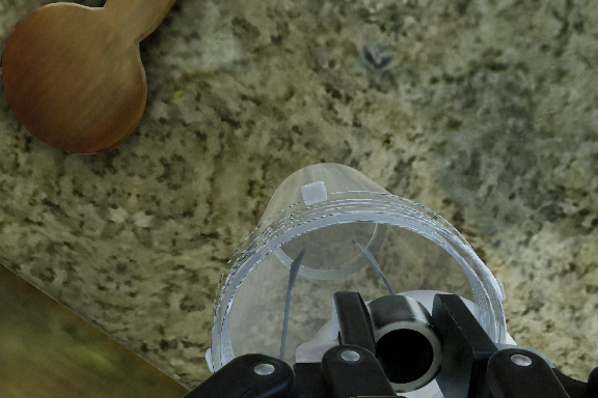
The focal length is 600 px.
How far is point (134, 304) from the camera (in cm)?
37.4
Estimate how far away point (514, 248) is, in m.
0.353
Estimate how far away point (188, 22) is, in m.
0.316
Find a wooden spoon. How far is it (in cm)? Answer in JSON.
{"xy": [73, 48], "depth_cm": 31.1}
